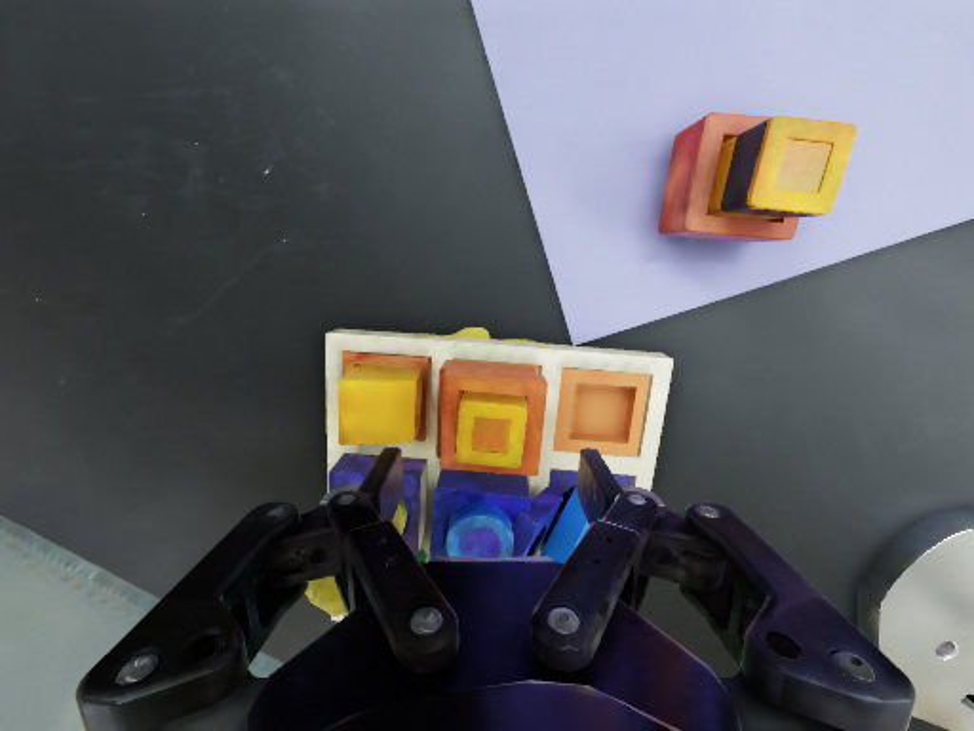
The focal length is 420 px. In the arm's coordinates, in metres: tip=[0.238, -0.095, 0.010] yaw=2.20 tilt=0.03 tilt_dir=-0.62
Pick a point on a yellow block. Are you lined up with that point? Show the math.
Yellow block: at (389, 408)
Spot straight below the gripper: (492, 427)
Gap right in the image: about -0.059 m
Gap up in the image: about 0.002 m
Image right, in the arm's axes = (cos(yaw), sin(yaw)) = (cos(2.20), sin(2.20)) = (-0.589, 0.808)
Image up, in the arm's axes = (-sin(yaw), cos(yaw)) = (-0.808, -0.589)
Move = gap right * image right + gap up * image up = -0.059 * (-0.589, 0.808) + 0.002 * (-0.808, -0.589) = (0.033, -0.049) m
Goal = tip + move = (0.238, -0.095) + (0.033, -0.049) = (0.271, -0.144) m
Distance to move = sqrt(0.033^2 + (-0.049)^2) = 0.059 m
Lined up (within 0.02 m)? 0.059 >= 0.02, so no
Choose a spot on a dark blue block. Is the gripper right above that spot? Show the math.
Dark blue block: at (522, 530)
Spot straight below the gripper: (492, 427)
Gap right in the image: about 0.018 m
Gap up in the image: about -0.062 m
Image right, in the arm's axes = (cos(yaw), sin(yaw)) = (cos(2.20), sin(2.20)) = (-0.589, 0.808)
Image up, in the arm's axes = (-sin(yaw), cos(yaw)) = (-0.808, -0.589)
Move = gap right * image right + gap up * image up = 0.018 * (-0.589, 0.808) + (-0.062) * (-0.808, -0.589) = (0.039, 0.051) m
Goal = tip + move = (0.238, -0.095) + (0.039, 0.051) = (0.277, -0.044) m
Distance to move = sqrt(0.039^2 + 0.051^2) = 0.064 m
Lined up (within 0.02 m)? 0.064 >= 0.02, so no
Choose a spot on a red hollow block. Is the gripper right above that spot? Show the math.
Red hollow block: at (685, 197)
Spot straight below the gripper: (492, 427)
Gap right in the image: about 0.098 m
Gap up in the image: about 0.114 m
Image right, in the arm's axes = (cos(yaw), sin(yaw)) = (cos(2.20), sin(2.20)) = (-0.589, 0.808)
Image up, in the arm's axes = (-sin(yaw), cos(yaw)) = (-0.808, -0.589)
Move = gap right * image right + gap up * image up = 0.098 * (-0.589, 0.808) + 0.114 * (-0.808, -0.589) = (-0.150, 0.012) m
Goal = tip + move = (0.238, -0.095) + (-0.150, 0.012) = (0.088, -0.083) m
Distance to move = sqrt((-0.150)^2 + 0.012^2) = 0.150 m
Lined up (within 0.02 m)? 0.150 >= 0.02, so no
